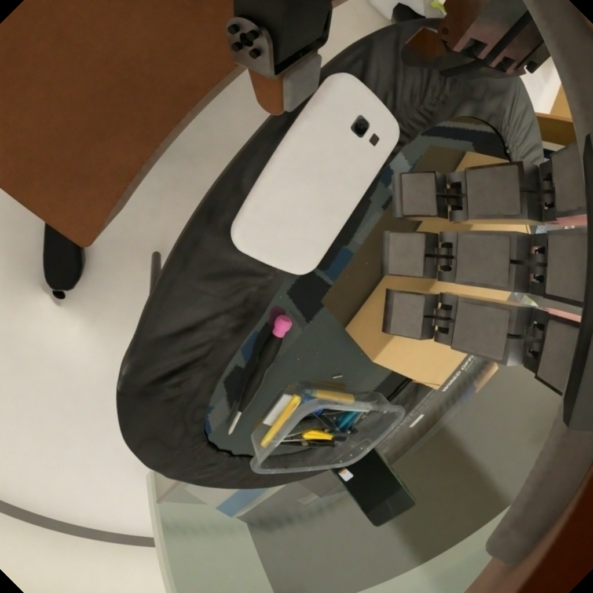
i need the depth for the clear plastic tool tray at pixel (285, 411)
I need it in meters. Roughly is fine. around 0.23 m
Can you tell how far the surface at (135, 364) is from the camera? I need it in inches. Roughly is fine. around 7 in
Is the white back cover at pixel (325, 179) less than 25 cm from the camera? yes
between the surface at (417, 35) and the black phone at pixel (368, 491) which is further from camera the black phone at pixel (368, 491)
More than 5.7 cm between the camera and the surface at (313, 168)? yes
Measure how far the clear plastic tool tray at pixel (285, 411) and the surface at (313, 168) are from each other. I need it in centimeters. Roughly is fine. around 20 cm
